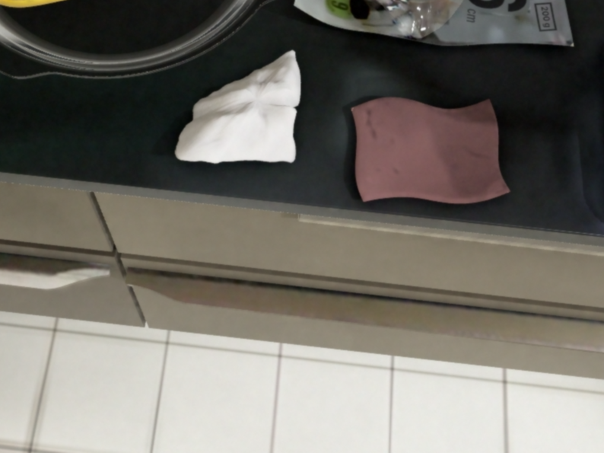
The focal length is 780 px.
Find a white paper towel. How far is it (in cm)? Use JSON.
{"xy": [273, 88], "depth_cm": 61.5}
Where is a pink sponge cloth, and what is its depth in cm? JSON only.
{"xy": [465, 163], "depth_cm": 62.3}
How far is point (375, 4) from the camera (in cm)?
67.4
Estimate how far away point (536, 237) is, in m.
0.629
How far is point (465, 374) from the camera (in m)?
1.401
